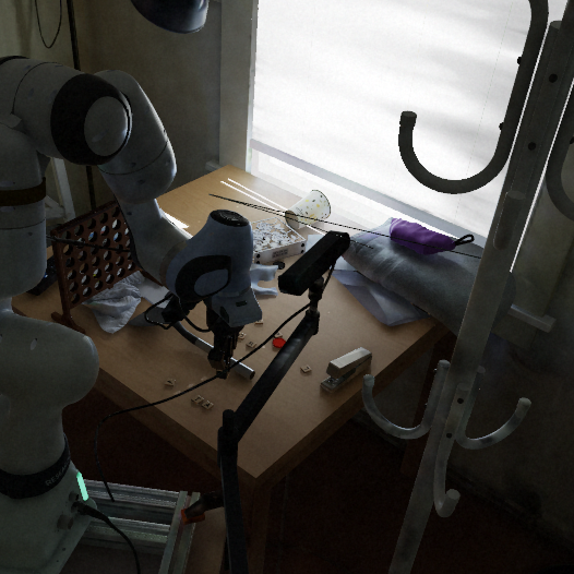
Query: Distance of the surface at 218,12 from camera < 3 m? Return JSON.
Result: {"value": true}
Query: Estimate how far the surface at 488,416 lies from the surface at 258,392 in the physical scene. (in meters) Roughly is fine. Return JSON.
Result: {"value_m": 1.30}
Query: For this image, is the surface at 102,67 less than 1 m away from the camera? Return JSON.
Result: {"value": false}
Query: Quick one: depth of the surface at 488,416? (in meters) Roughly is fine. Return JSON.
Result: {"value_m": 2.14}
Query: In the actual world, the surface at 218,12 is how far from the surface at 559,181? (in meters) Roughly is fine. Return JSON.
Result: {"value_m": 1.55}
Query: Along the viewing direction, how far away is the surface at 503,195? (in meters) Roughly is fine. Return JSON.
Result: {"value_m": 0.89}
